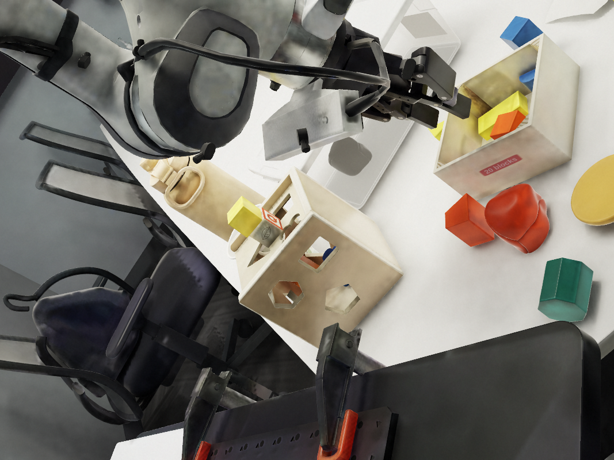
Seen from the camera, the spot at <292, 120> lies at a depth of 0.68 m.
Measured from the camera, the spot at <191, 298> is 2.17 m away.
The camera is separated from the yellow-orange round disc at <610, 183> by 0.66 m.
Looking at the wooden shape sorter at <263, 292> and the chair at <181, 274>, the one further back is the chair.
